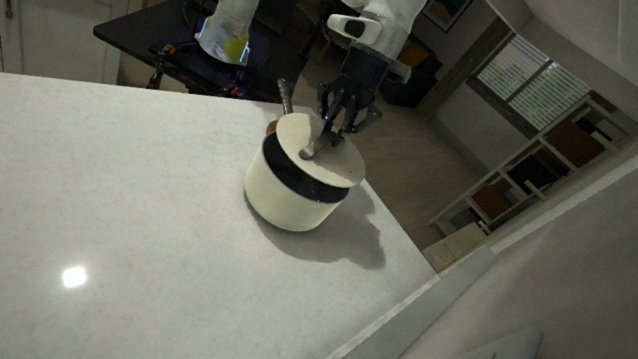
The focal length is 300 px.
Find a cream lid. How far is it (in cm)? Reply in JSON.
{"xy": [290, 135], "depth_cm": 56.8}
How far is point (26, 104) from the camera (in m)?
0.496
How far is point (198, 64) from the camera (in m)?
1.000
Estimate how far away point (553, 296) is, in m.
0.223
